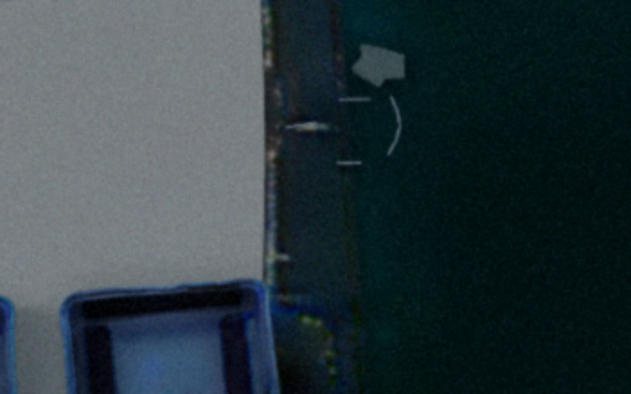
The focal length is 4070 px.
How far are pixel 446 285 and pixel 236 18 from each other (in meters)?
0.11

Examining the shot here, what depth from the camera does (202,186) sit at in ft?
4.19

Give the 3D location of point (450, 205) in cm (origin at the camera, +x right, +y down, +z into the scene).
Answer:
(4.2, 0.3, 128.1)

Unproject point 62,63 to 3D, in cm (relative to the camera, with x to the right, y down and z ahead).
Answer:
(-8.1, -4.2, 129.5)

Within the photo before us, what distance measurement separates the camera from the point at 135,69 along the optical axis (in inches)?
50.98

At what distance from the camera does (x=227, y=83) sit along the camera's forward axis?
4.242ft

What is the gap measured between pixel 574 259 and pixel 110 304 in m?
0.15

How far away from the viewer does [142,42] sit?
1.30 metres

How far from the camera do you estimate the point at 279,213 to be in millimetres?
1275

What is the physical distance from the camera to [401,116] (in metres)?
1.29

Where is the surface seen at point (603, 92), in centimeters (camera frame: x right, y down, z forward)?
(9.2, -3.3, 130.0)

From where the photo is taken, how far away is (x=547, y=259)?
1.27m

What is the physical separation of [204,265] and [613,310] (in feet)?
0.42

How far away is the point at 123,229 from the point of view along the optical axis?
1.27 metres

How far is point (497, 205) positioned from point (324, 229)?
0.06 meters

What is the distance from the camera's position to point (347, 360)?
4.109 ft
